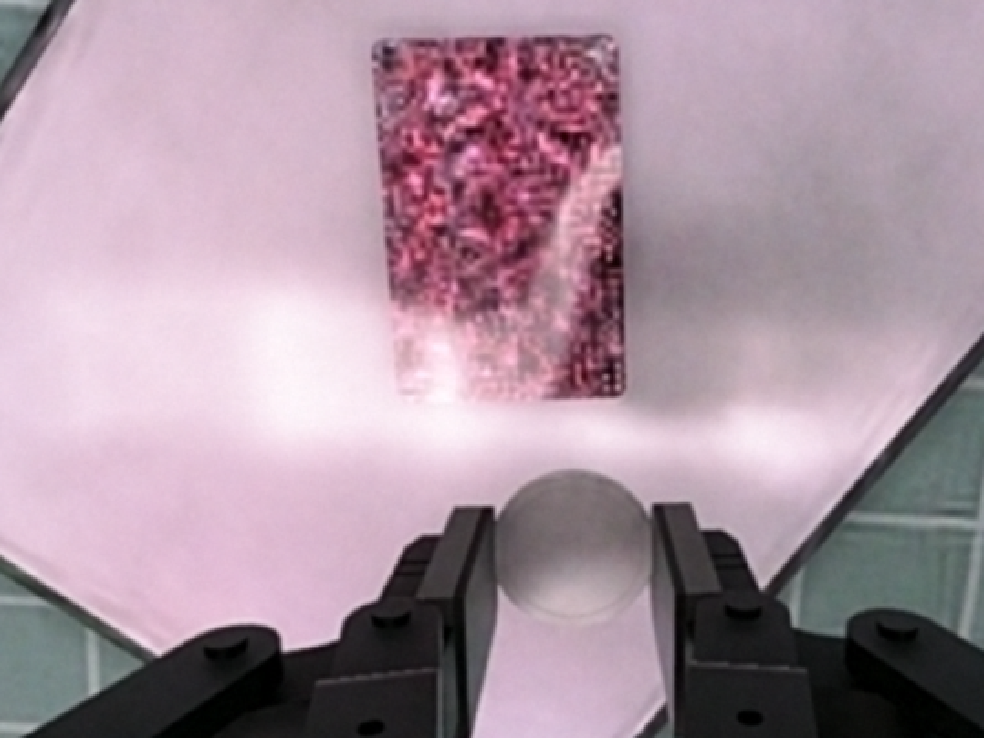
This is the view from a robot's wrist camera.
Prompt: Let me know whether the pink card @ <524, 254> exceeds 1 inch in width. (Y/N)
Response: Y

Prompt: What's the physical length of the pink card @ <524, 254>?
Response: That's around 3.4 inches.

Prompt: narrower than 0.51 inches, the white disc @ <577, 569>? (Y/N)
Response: N

